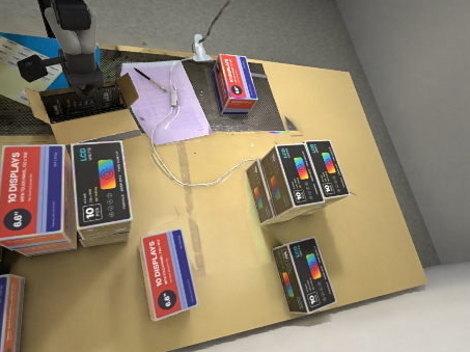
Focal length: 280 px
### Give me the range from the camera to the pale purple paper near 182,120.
894 mm.

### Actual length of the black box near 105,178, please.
191 mm.

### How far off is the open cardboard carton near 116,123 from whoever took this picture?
700 mm.

